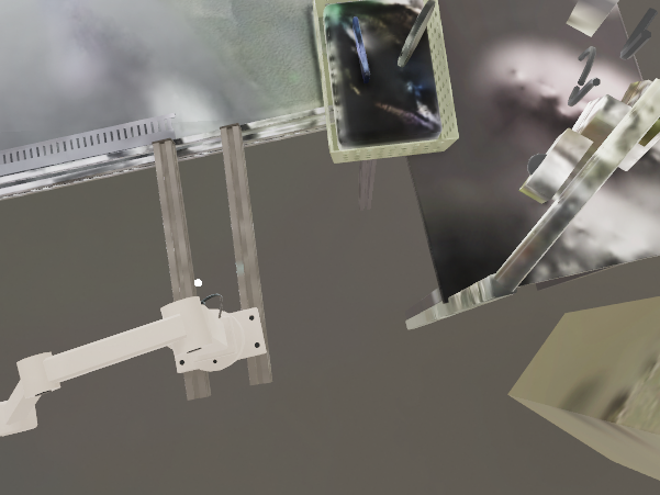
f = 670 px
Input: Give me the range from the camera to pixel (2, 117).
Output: 42.6 inches
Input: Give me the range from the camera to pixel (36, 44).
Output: 43.3 inches
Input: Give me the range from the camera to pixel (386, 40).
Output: 40.0 inches
